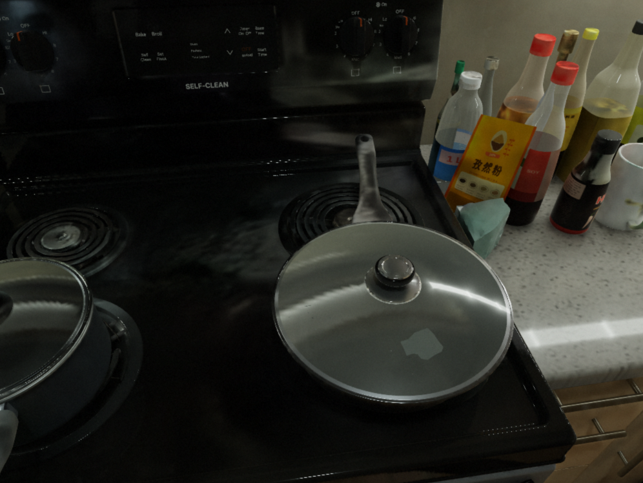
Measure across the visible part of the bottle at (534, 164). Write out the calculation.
Actual size ≈ 26.7 cm
Edges: (519, 226), (562, 60)
Size in pixels = sqrt((562 - 519)^2 + (226 - 60)^2) = 171 px
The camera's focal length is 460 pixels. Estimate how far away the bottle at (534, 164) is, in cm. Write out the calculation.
Depth = focal length * actual size / size in pixels = 460 * 26.7 / 171 = 71.8 cm
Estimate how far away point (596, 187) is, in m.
0.739
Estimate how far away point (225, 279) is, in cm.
65.3
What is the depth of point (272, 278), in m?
0.655
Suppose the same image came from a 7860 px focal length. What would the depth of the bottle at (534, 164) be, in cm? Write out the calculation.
Depth = focal length * actual size / size in pixels = 7860 * 26.7 / 171 = 1227.3 cm
